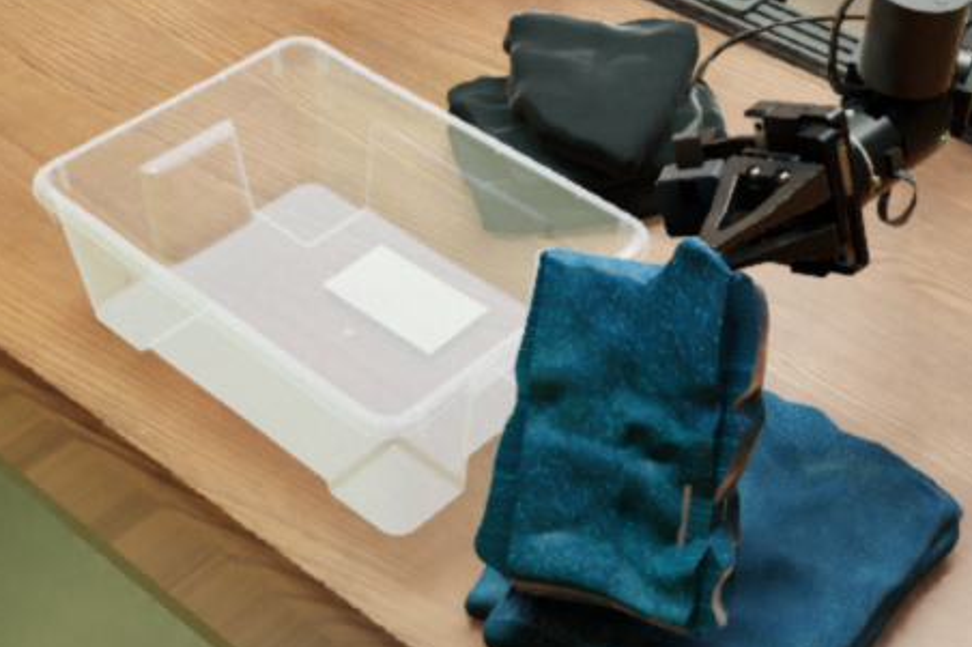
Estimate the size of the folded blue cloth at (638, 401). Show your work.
Physical span ≈ 20.9 cm
Opposite edges: (596, 603), (668, 260)
Span in the image = √((668 - 596)² + (603 - 260)²) = 350 px
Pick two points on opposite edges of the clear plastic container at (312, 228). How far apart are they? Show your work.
Physical span ≈ 28.4 cm
Opposite edges: (208, 391), (425, 101)
Span in the image = √((425 - 208)² + (391 - 101)²) = 362 px
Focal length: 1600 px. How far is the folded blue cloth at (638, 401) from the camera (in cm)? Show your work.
Depth = focal length · physical span / span in the image = 1600 · 20.9 / 350 = 95.5 cm
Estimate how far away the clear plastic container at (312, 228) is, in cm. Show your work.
Depth = focal length · physical span / span in the image = 1600 · 28.4 / 362 = 125.5 cm
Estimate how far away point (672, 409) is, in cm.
92.0
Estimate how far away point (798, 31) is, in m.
1.563
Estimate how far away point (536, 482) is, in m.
0.950
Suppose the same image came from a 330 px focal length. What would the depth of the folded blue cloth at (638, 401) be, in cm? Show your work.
Depth = focal length · physical span / span in the image = 330 · 20.9 / 350 = 19.7 cm
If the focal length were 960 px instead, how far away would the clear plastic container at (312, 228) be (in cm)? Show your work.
Depth = focal length · physical span / span in the image = 960 · 28.4 / 362 = 75.3 cm
